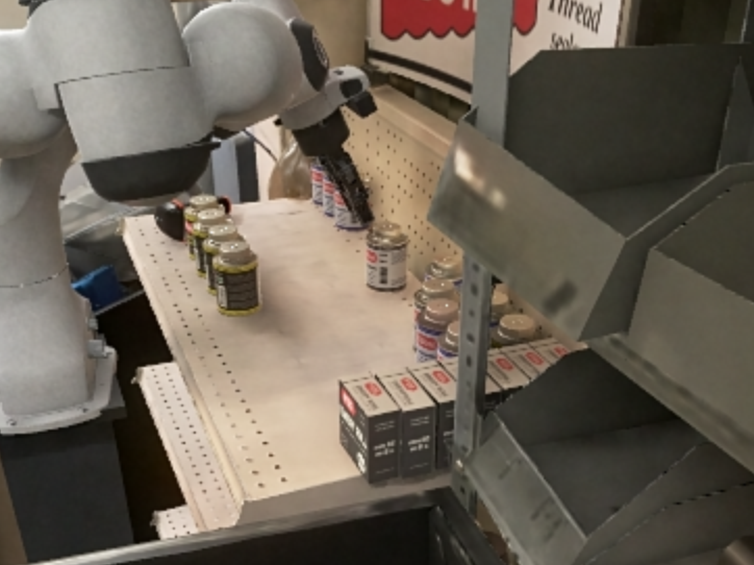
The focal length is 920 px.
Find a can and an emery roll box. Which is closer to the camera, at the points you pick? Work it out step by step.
Can: at (388, 240), depth ≈ 139.4 cm
Emery roll box: at (371, 405), depth ≈ 98.1 cm
Depths: 98.1 < 139.4
Closer: emery roll box
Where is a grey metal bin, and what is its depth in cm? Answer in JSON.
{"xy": [567, 182], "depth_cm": 88.5}
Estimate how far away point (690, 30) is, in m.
1.051
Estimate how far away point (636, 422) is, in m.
1.013
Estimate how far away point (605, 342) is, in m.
0.689
